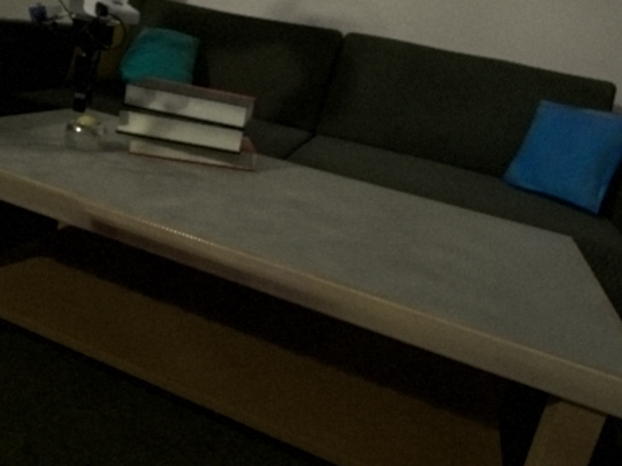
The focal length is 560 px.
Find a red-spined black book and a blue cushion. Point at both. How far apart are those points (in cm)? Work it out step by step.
Red-spined black book: pixel (160, 98), depth ≈ 107.5 cm
Blue cushion: pixel (567, 147), depth ≈ 146.5 cm
Offset in the image plane ≈ 101.0 cm
Depth offset = 146.5 − 107.5 = 39.0 cm
Distance = √(offset in the image plane² + depth offset²) = √(101.0² + 39.0²) = 108.3 cm
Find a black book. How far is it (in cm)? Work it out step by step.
Position in the image: (184, 133)
Opposite edges: (119, 119), (240, 141)
Span in pixels = √((240 − 119)² + (141 − 119)²) = 123 px
Physical span ≈ 23.1 cm
Distance from the camera = focal length × physical span ÷ span in pixels = 560 × 23.1 ÷ 123 = 105.2 cm
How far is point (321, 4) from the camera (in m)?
2.05
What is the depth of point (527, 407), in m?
1.27
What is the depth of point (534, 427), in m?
1.20
